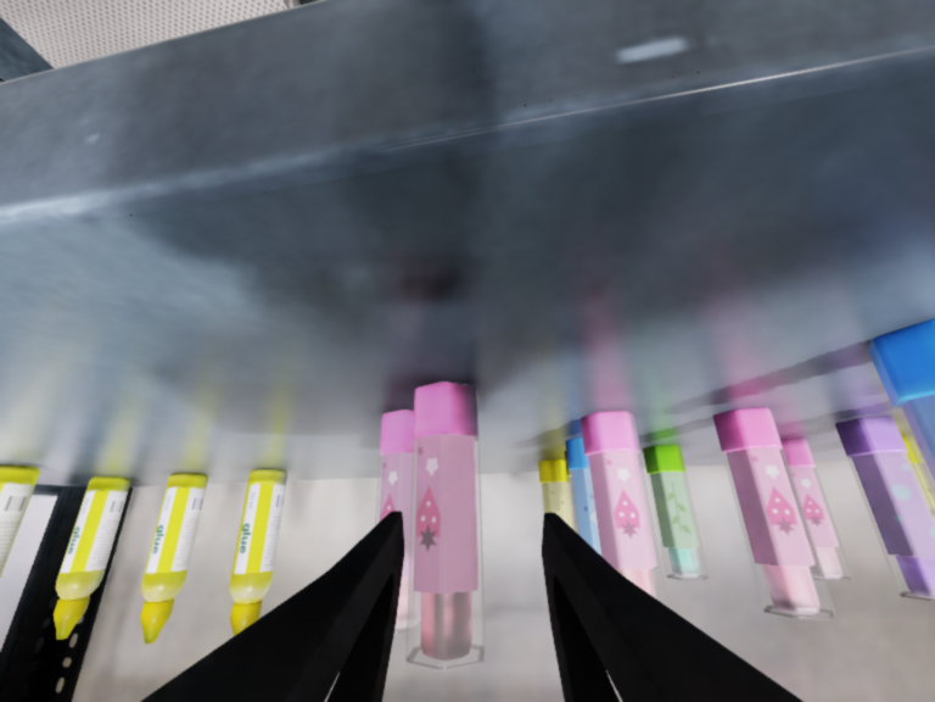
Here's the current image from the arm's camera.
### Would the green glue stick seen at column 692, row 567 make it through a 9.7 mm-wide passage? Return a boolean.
False

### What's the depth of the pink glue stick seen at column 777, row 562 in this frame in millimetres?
147

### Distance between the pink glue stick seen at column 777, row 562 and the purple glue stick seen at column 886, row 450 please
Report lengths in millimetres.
91

